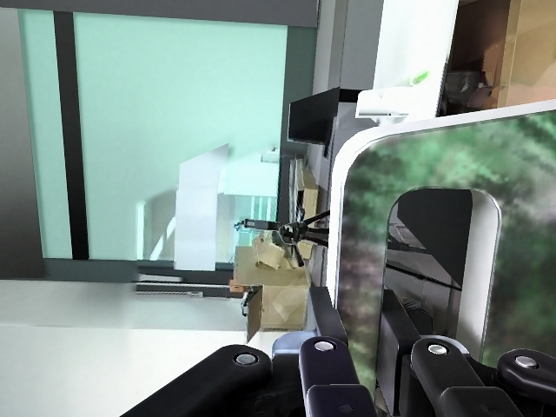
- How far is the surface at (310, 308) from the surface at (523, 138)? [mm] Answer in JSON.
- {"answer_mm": 76}
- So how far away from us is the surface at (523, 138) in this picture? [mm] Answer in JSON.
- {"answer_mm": 139}
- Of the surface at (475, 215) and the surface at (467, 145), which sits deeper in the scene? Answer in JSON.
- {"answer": "surface at (475, 215)"}
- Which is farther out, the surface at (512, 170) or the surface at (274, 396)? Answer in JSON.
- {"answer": "surface at (512, 170)"}
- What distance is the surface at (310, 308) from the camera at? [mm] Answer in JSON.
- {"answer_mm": 160}
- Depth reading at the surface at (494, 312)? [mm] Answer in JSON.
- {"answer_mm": 152}
